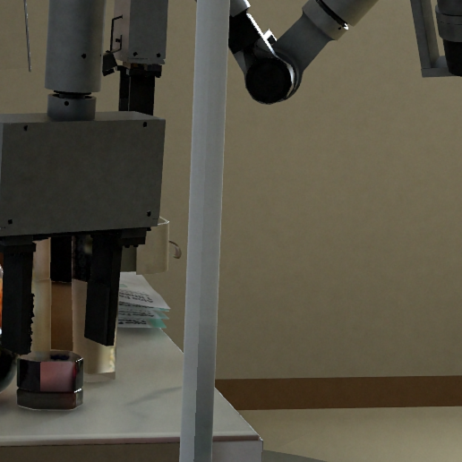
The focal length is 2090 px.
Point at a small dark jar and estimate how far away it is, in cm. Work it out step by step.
Location: (48, 370)
Opposite edges: (17, 380), (83, 380)
Apparent size = 83 - 17 = 66 px
Physical size ≈ 5.0 cm
Distance from the camera = focal length × physical size / apparent size = 2090 × 5.0 / 66 = 158.3 cm
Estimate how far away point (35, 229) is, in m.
1.528
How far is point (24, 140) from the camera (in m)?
1.509
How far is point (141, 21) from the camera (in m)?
2.393
